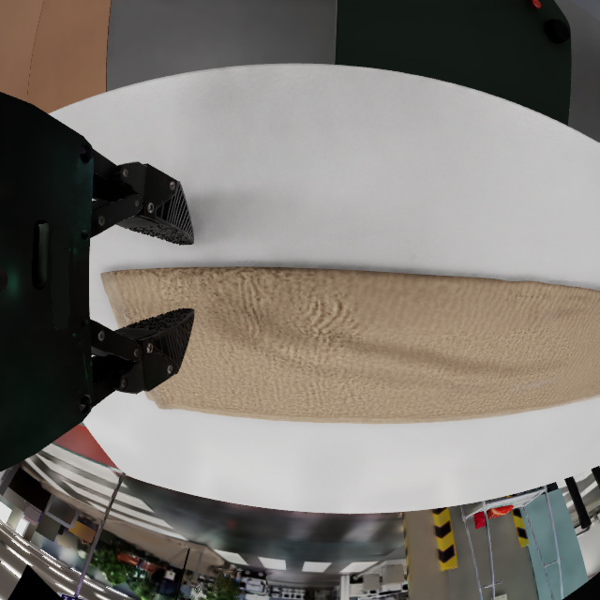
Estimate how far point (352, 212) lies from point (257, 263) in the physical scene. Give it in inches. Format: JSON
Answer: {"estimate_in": 2.8}
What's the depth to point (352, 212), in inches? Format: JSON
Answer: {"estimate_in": 7.0}
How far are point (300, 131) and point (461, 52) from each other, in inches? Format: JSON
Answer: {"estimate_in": 23.8}
